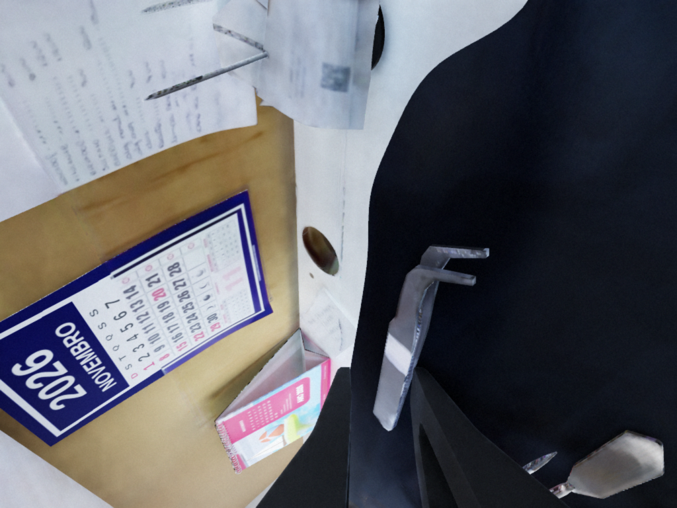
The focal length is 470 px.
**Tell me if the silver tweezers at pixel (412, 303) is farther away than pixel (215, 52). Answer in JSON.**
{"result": false}

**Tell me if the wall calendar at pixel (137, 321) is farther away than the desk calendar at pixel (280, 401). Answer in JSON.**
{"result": false}

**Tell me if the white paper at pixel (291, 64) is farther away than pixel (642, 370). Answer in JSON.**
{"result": true}

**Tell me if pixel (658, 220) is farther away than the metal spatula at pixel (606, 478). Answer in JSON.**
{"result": false}

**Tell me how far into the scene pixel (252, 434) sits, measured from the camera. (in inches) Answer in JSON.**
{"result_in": 25.5}

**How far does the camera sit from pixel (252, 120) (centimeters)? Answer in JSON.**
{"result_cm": 34.1}

